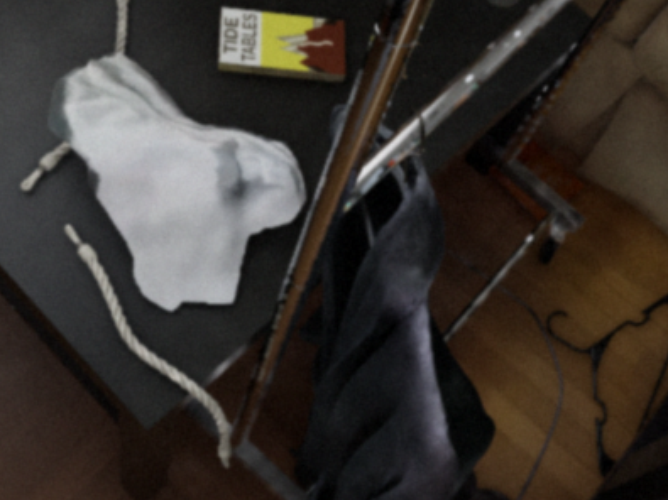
The soft cover book seen at (298, 56) is at a depth of 1.28m.
In the depth comparison of the rope seen at (191, 389) and the hanger seen at (594, 350), the closer one is the rope.
Out of point (320, 434) and point (339, 489), the one further from the camera is point (320, 434).
